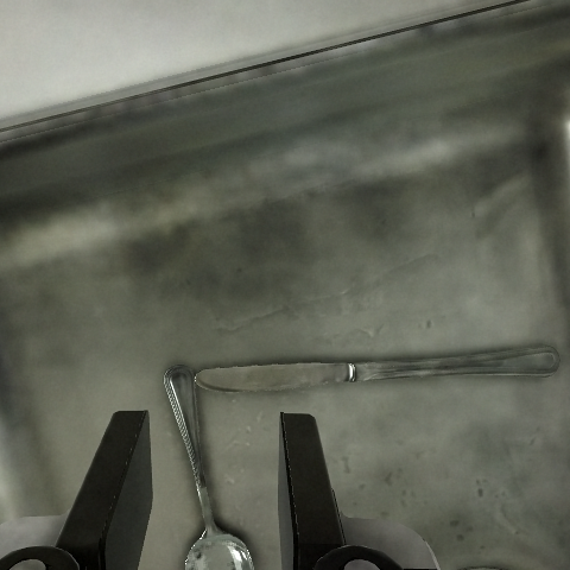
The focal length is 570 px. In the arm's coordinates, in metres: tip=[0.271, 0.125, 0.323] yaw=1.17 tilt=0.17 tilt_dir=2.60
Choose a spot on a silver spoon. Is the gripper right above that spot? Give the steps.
Silver spoon: pixel (219, 556)
Where the gripper would land: (220, 295)
Offset right in the picture: about -0.001 m
Offset up in the picture: about -0.163 m
Picture right, in the arm's axes = (cos(yaw), sin(yaw)) = (cos(1.17), sin(1.17)) = (0.390, 0.921)
Picture up, in the arm's axes = (-sin(yaw), cos(yaw)) = (-0.921, 0.390)
Move = offset right * picture right + offset up * picture up = -0.001 * (0.390, 0.921) + (-0.163) * (-0.921, 0.390) = (0.150, -0.064) m
New position = tip + move = (0.271, 0.125) + (0.150, -0.064) = (0.421, 0.061) m
Distance to move = sqrt(0.150^2 + (-0.064)^2) = 0.163 m
Lined up (within 0.02 m)? 0.163 >= 0.02, so no
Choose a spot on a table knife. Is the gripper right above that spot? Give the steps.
Table knife: pixel (274, 375)
Where the gripper would land: (220, 295)
Offset right in the picture: about 0.032 m
Offset up in the picture: about -0.048 m
Picture right, in the arm's axes = (cos(yaw), sin(yaw)) = (cos(1.17), sin(1.17)) = (0.390, 0.921)
Picture up, in the arm's axes = (-sin(yaw), cos(yaw)) = (-0.921, 0.390)
Move = offset right * picture right + offset up * picture up = 0.032 * (0.390, 0.921) + (-0.048) * (-0.921, 0.390) = (0.057, 0.011) m
New position = tip + move = (0.271, 0.125) + (0.057, 0.011) = (0.328, 0.136) m
Distance to move = sqrt(0.057^2 + 0.011^2) = 0.058 m
Lined up (within 0.02 m)? 0.058 >= 0.02, so no
